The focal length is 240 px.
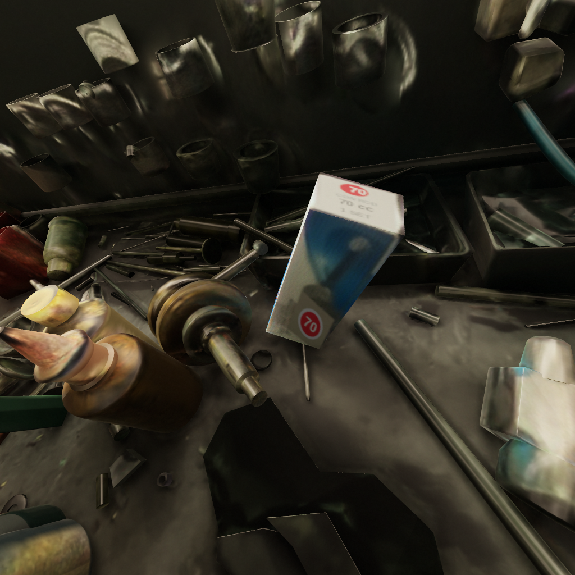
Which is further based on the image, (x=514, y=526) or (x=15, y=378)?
(x=15, y=378)

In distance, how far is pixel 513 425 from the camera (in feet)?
0.48

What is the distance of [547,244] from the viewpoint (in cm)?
20.6

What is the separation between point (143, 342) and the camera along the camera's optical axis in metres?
0.17

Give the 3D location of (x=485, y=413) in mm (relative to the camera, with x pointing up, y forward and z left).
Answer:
(-89, 170, -140)

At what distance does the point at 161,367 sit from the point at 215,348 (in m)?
0.04

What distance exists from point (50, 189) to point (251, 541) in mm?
519

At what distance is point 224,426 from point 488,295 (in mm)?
269

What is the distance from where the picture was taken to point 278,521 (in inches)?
5.27

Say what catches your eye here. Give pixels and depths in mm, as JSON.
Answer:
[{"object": "crankshaft", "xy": [191, 316], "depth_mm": 205}, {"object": "dark hollow cylinder", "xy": [262, 166], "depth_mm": 296}, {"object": "long thin metal rod", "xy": [492, 494], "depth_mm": 146}]

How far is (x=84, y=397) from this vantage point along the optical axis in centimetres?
14.8

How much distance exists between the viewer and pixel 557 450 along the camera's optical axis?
13.2 cm

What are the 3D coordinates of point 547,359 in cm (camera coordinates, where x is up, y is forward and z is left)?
(-4.6, 15.2, -16.5)

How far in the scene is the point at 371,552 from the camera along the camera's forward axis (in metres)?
0.14

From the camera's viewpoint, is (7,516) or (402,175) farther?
(402,175)

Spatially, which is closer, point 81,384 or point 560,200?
point 81,384

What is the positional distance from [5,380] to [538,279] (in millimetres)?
552

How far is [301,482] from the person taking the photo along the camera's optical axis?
6.39 inches
